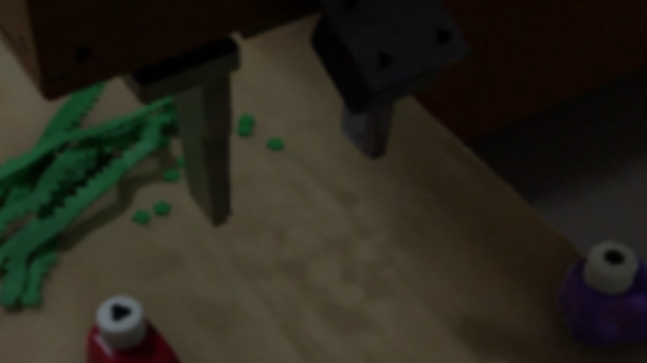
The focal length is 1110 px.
Query: Who's closer to the camera, the purple craft punch at (622, 307) or the surface at (78, 129)?
Result: the purple craft punch at (622, 307)
Query: Camera distance of the surface at (603, 24)?
Result: about 153.0 centimetres
Query: farther from camera: the surface at (92, 15) or the surface at (228, 233)?
Result: the surface at (228, 233)
Query: Based on this photo, what's the distance between the purple craft punch at (622, 307) and the surface at (603, 24)?
Result: about 120.8 centimetres
Query: What is the distance between the camera and the surface at (55, 285)?
Result: about 39.7 centimetres
Query: The surface at (322, 256): less than 90 centimetres from camera? Answer yes or no.
Result: yes
Query: In the actual world, the surface at (322, 256) is how far from the surface at (228, 233)?
Result: about 3.7 centimetres
Query: Give the depth of the surface at (378, 333) relative to the camera.
Result: about 38.8 centimetres
